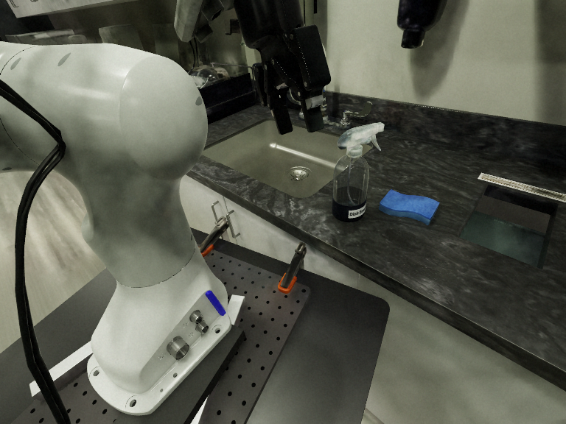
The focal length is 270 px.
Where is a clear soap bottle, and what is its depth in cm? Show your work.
Position in the image: (354, 176)
Edge pixels: (333, 188), (366, 189)
Size in pixels = √((366 − 333)² + (189 − 188)²) = 33 px
True size ≈ 7.1 cm
Distance = focal length × true size / size in pixels = 270 × 7.1 / 33 = 58.1 cm
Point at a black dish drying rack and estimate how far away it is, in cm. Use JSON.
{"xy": [214, 98], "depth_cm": 118.3}
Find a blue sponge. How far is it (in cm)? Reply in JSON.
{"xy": [411, 207], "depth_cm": 60.4}
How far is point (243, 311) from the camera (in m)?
0.49
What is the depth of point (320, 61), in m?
0.28
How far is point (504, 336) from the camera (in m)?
0.40
